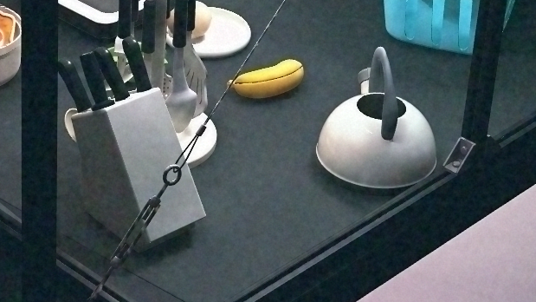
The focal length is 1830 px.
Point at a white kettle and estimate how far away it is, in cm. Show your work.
Pixel: (377, 145)
Edge pixels: (316, 164), (413, 105)
Span in pixels = sqrt((413 - 316)^2 + (164 - 105)^2) = 114 px
Real span: about 11.7 cm
Distance = focal length * real span / span in pixels = 1830 * 11.7 / 114 = 187.8 cm
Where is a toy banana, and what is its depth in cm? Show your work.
Pixel: (282, 81)
Edge pixels: (237, 92), (303, 70)
Span in pixels = sqrt((303 - 237)^2 + (92 - 70)^2) = 70 px
Real span: about 8.0 cm
Distance = focal length * real span / span in pixels = 1830 * 8.0 / 70 = 209.1 cm
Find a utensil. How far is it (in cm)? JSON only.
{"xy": [179, 98], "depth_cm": 189.8}
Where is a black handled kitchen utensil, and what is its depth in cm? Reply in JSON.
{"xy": [149, 22], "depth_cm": 184.3}
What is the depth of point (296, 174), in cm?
191.0
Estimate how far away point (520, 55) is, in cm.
214.8
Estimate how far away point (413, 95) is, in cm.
205.8
